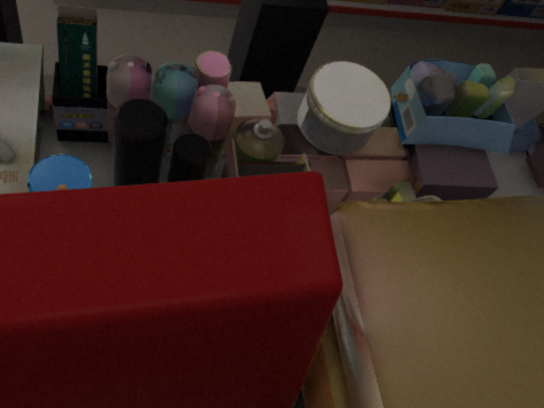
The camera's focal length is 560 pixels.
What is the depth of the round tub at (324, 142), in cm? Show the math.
Real size ≈ 10.8 cm
Opposite edges: (297, 113), (362, 147)
Size in the image = √((362 − 297)² + (147 − 113)²) = 73 px
Distance from the camera = focal length × real size / size in the image = 560 × 10.8 / 73 = 82.8 cm
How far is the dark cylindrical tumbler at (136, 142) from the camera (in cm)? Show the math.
Real size ≈ 6.0 cm
Opposite edges: (113, 142), (164, 143)
Size in the image = √((164 − 113)² + (143 − 142)²) = 51 px
Distance from the camera = focal length × real size / size in the image = 560 × 6.0 / 51 = 65.9 cm
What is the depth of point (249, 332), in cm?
40.1
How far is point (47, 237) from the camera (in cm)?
37.3
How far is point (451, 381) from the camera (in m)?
0.405
